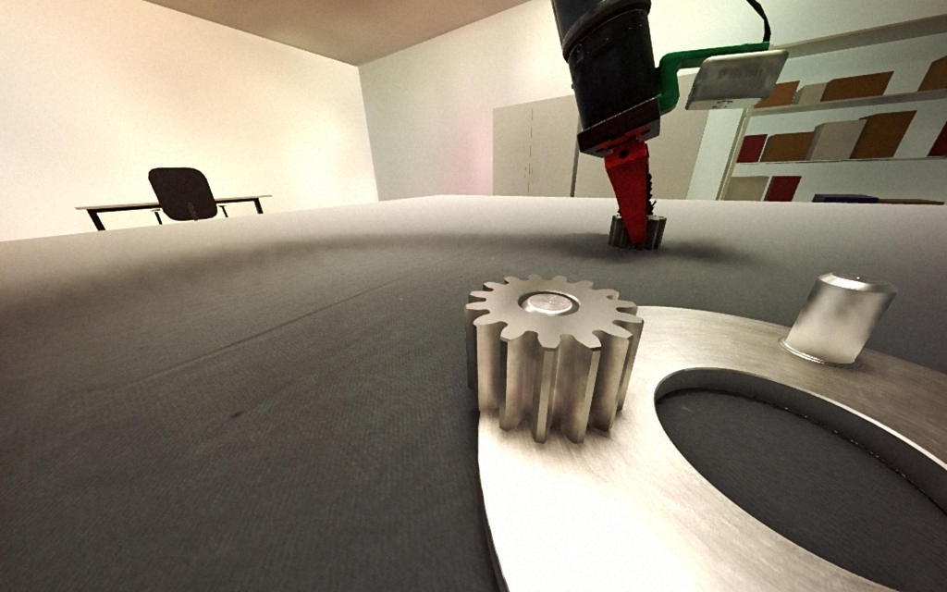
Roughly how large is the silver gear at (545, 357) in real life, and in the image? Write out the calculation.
Actual size ≈ 4.1 cm
Opposite edges: (465, 337), (629, 378)
Size in pixels = √((629 - 465)² + (378 - 337)²) = 169 px
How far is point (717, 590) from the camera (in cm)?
4.0
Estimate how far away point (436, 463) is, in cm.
6.7
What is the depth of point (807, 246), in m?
0.24
